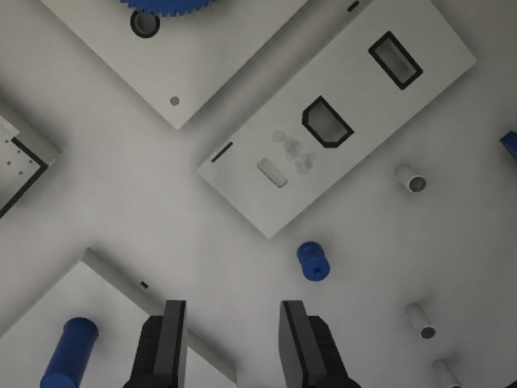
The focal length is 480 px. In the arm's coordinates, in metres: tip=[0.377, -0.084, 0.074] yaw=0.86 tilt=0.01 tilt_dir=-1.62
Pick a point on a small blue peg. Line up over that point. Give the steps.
Small blue peg: pixel (315, 258)
Spot straight below the gripper: (227, 236)
Offset right in the image ≈ 0.038 m
Offset up in the image ≈ -0.003 m
Image right, in the arm's axes = (cos(yaw), sin(yaw)) = (cos(0.86), sin(0.86)) = (0.652, 0.758)
Image up, in the arm's axes = (-sin(yaw), cos(yaw)) = (-0.758, 0.652)
Move = offset right * image right + offset up * image up = 0.038 * (0.652, 0.758) + (-0.003) * (-0.758, 0.652) = (0.027, 0.027) m
Goal = tip + move = (0.377, -0.084) + (0.027, 0.027) = (0.404, -0.057) m
Length of the move = sqrt(0.027^2 + 0.027^2) = 0.038 m
Lined up before the move (within 0.02 m)? 0.038 >= 0.02, so no
